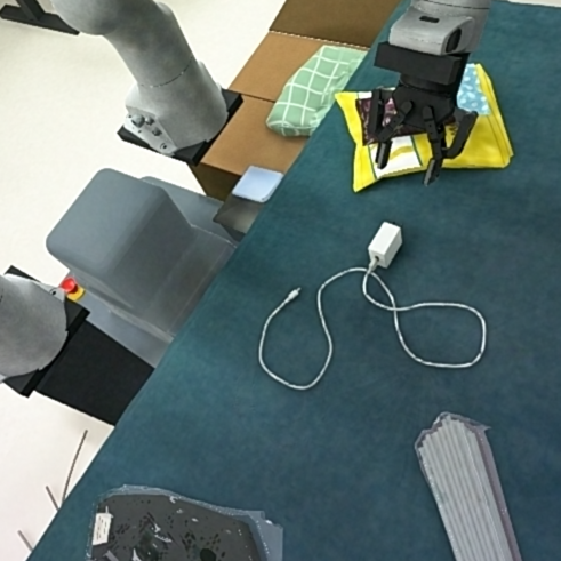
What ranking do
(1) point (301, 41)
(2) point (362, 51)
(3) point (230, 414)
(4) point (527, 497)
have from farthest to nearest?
1. (1) point (301, 41)
2. (2) point (362, 51)
3. (3) point (230, 414)
4. (4) point (527, 497)

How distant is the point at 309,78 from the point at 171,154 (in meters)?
0.440

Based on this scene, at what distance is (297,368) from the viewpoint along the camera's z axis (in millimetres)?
780

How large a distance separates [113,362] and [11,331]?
23.6 cm

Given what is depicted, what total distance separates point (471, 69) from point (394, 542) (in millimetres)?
690

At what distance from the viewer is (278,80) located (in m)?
1.355

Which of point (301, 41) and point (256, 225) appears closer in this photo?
point (256, 225)

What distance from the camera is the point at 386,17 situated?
4.388ft

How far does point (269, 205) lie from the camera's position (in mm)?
929

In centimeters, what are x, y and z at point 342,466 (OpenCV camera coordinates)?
(8.0, 24.1, 70.3)

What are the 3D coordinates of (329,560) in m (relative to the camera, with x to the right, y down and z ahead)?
(0.059, 0.339, 0.657)

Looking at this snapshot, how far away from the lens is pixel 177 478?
750mm

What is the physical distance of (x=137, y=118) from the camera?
3.311ft

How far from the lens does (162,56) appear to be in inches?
33.97

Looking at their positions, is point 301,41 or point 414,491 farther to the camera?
point 301,41

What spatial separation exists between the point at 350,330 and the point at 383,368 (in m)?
0.073

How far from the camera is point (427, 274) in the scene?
79.6 cm
